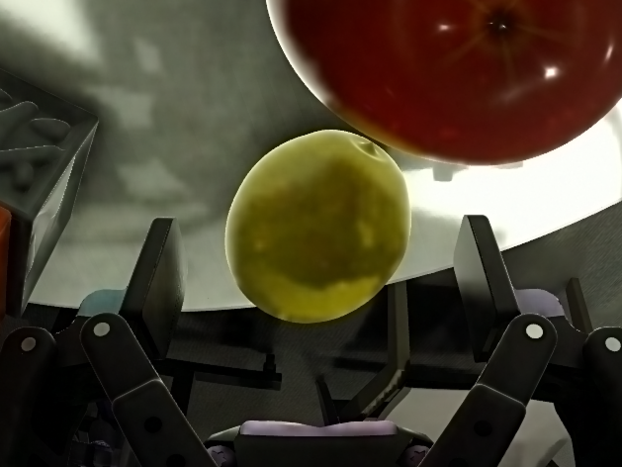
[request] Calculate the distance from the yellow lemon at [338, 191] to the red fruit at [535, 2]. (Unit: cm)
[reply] ~7.2 centimeters
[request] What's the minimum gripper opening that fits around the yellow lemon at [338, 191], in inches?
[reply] ~2.2 inches
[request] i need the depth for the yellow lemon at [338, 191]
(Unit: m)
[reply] ~0.124 meters
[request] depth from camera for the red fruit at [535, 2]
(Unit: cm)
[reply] ~6.5 centimeters
